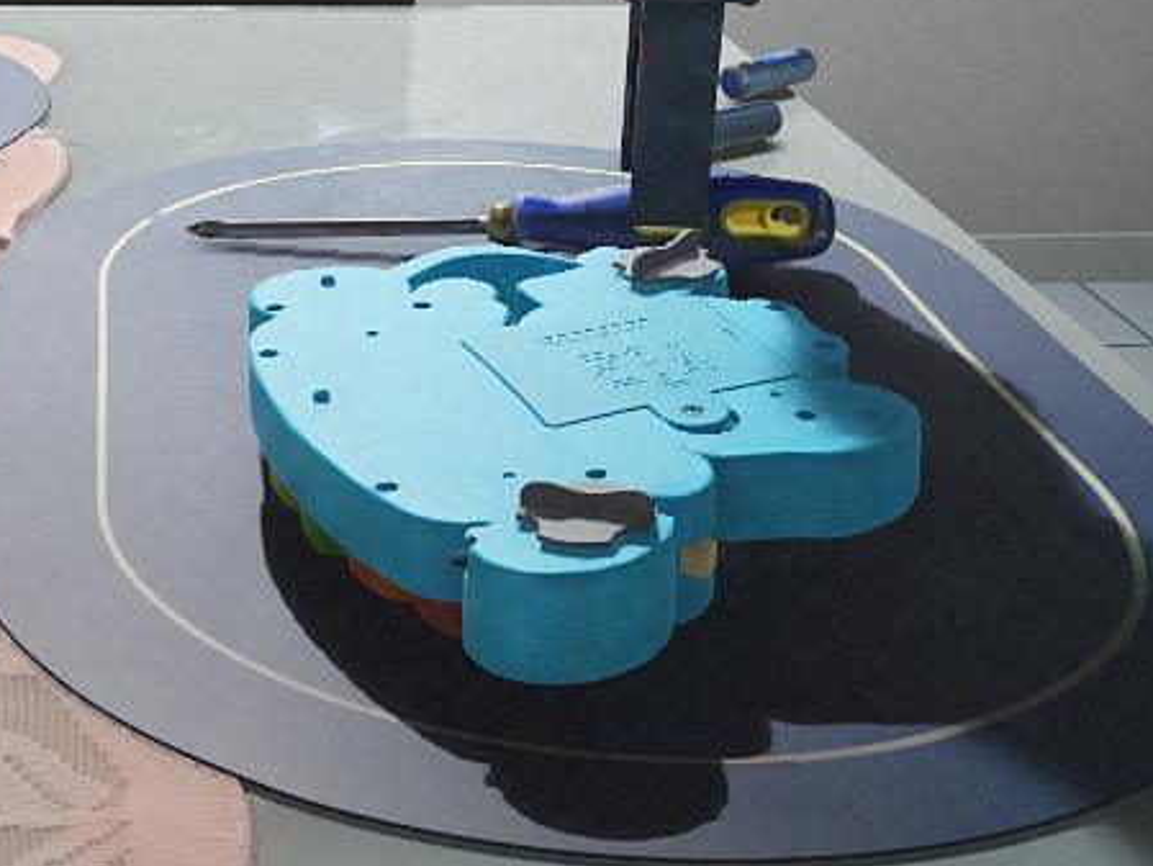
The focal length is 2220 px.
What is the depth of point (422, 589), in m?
0.437
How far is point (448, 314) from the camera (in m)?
0.525
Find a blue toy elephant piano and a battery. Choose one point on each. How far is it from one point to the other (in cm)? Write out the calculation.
Blue toy elephant piano: at (530, 533), depth ≈ 42.4 cm
Battery: at (756, 116), depth ≈ 82.3 cm
Gap in the image plane ≈ 14.9 cm
Depth gap = 82.3 - 42.4 = 39.9 cm
Straight-line distance = sqrt(gap in the image plane^2 + depth gap^2) = sqrt(14.9^2 + 39.9^2) = 42.6 cm
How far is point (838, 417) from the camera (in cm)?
46.7
